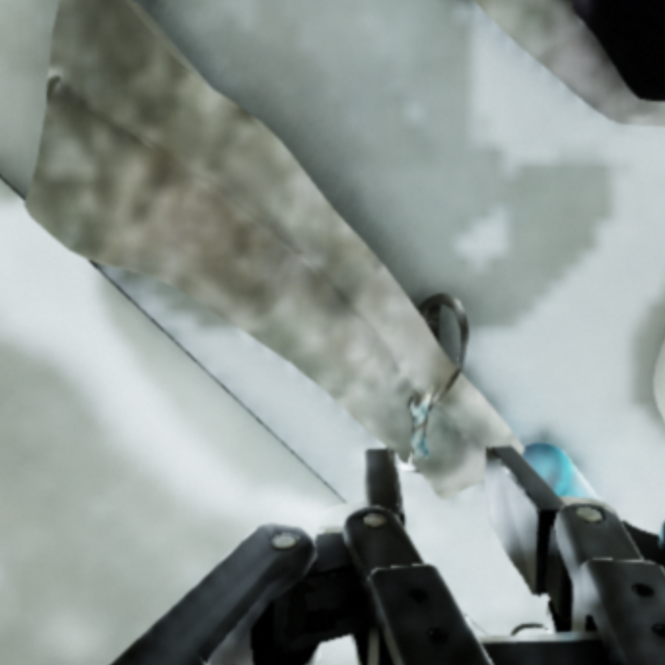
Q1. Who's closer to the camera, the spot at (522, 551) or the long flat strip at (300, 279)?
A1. the spot at (522, 551)

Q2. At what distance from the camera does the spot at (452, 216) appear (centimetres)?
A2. Somewhere near 16.7 centimetres.

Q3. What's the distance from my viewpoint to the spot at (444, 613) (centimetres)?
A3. It's 8.5 centimetres away.

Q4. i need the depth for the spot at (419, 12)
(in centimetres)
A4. 13.5 centimetres from the camera.

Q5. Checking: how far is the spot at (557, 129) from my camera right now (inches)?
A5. 6.0 inches from the camera.

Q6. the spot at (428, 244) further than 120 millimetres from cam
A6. Yes.

